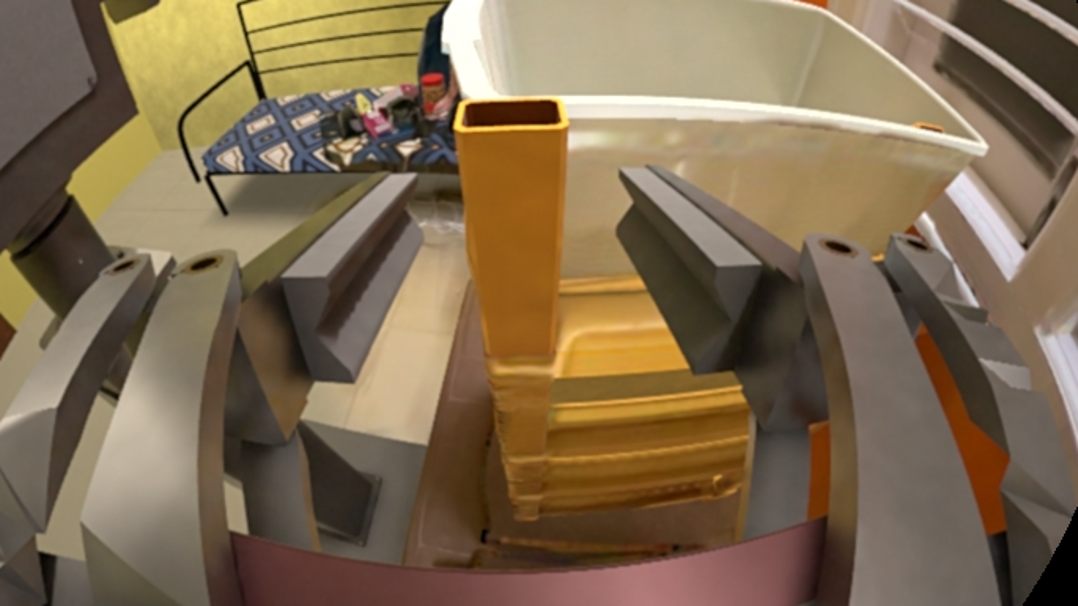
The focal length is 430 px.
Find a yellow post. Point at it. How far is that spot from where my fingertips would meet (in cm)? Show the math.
Where the fingertips would meet: at (518, 199), depth ≈ 11.8 cm
Yellow post: at (496, 170), depth ≈ 13.0 cm
Forward = object depth - fingertip depth = 13.0 - 11.8 = 1.2 cm
Right of the fingertips ≈ -0.7 cm
Down from the fingertips ≈ -1.0 cm
Straight-line distance = √(forward² + right² + down²) = √(1.2² + (-0.7)² + (-1.0)²) = 1.7 cm
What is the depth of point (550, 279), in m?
0.165
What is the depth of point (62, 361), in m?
0.024
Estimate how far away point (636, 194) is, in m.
0.094
